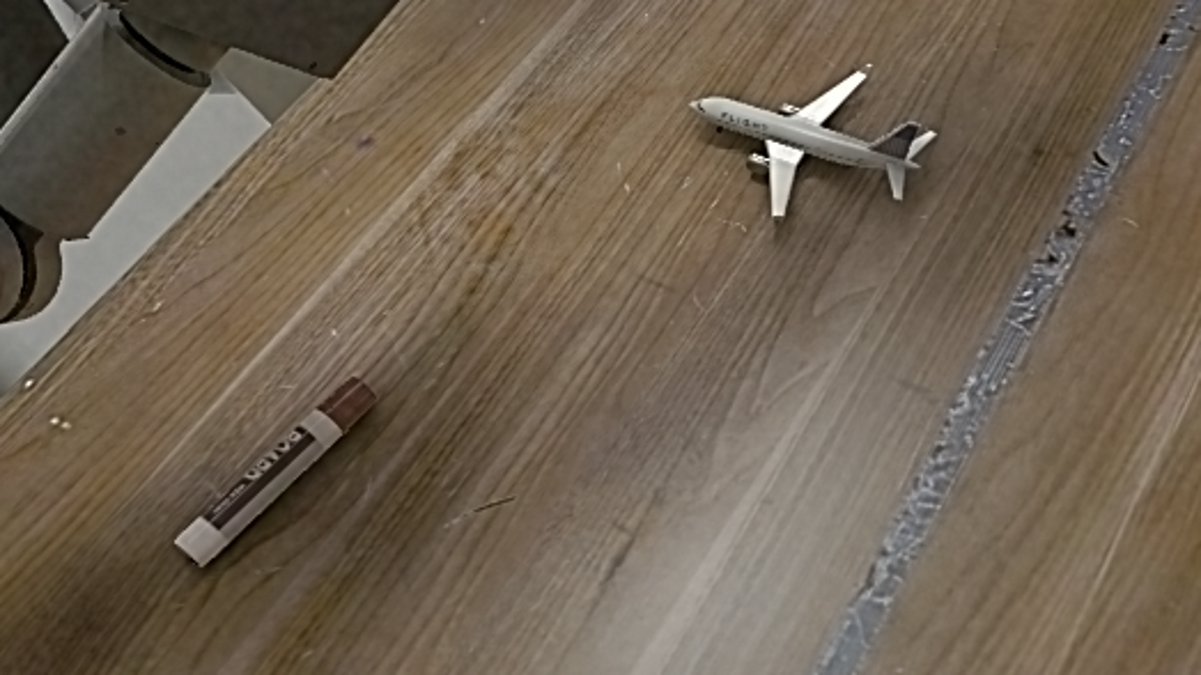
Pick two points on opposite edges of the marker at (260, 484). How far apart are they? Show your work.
True span ≈ 9.6 cm
Opposite edges: (186, 555), (330, 420)
Apparent span = √((330 - 186)² + (555 - 420)²) = 197 px
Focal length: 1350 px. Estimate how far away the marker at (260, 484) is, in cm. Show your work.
Distance from the camera = focal length × true span / apparent span = 1350 × 9.6 / 197 = 65.8 cm
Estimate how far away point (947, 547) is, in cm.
66.4
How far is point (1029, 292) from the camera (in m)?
0.743
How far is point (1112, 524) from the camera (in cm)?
66.8
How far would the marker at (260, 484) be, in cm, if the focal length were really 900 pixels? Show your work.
Distance from the camera = focal length × true span / apparent span = 900 × 9.6 / 197 = 43.9 cm
